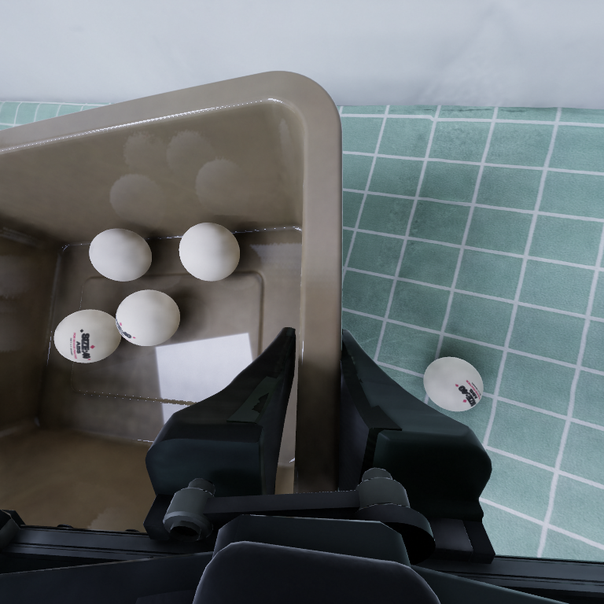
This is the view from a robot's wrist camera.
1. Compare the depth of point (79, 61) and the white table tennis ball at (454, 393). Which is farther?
Point (79, 61)
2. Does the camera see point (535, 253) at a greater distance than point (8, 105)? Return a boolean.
False
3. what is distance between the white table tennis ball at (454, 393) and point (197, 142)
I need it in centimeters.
22 centimetres
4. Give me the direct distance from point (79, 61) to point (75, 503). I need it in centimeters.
46 centimetres
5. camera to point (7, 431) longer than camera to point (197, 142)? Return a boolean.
True
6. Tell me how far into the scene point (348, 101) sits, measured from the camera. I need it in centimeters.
28 centimetres
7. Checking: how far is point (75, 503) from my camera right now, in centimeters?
15 centimetres
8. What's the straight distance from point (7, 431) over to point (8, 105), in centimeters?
53 centimetres
